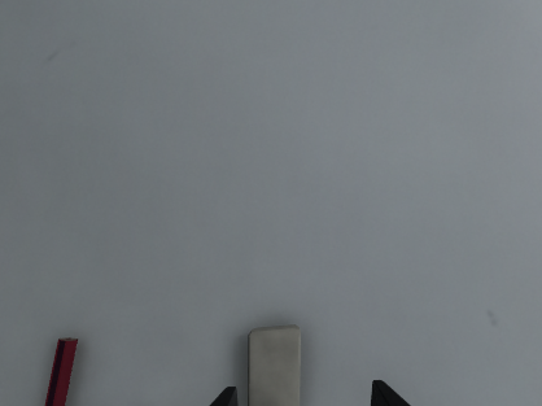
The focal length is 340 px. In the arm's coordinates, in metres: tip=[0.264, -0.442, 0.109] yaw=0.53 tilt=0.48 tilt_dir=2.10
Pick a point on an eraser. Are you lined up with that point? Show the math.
Eraser: at (265, 376)
Where the gripper would land: (301, 364)
Gap right in the picture ≈ -0.016 m
Gap up in the picture ≈ -0.002 m
Picture right, in the arm's axes = (cos(yaw), sin(yaw)) = (cos(0.53), sin(0.53)) = (0.863, 0.506)
Picture up, in the arm's axes = (-sin(yaw), cos(yaw)) = (-0.506, 0.863)
Move = gap right * picture right + gap up * picture up = -0.016 * (0.863, 0.506) + (-0.002) * (-0.506, 0.863) = (-0.013, -0.010) m
Target = tip + move = (0.264, -0.442) + (-0.013, -0.010) = (0.251, -0.452) m
Length of the move = sqrt((-0.013)^2 + (-0.010)^2) = 0.016 m
Lined up (within 0.02 m)? 0.016 < 0.02, so yes
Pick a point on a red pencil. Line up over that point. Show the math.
Red pencil: at (57, 389)
Where the gripper would land: (301, 364)
Gap right in the picture ≈ -0.108 m
Gap up in the picture ≈ -0.008 m
Picture right, in the arm's axes = (cos(yaw), sin(yaw)) = (cos(0.53), sin(0.53)) = (0.863, 0.506)
Picture up, in the arm's axes = (-sin(yaw), cos(yaw)) = (-0.506, 0.863)
Move = gap right * picture right + gap up * picture up = -0.108 * (0.863, 0.506) + (-0.008) * (-0.506, 0.863) = (-0.089, -0.062) m
Target = tip + move = (0.264, -0.442) + (-0.089, -0.062) = (0.175, -0.504) m
Length of the move = sqrt((-0.089)^2 + (-0.062)^2) = 0.108 m
Already lined up (within 0.02 m)? 0.108 >= 0.02, so no
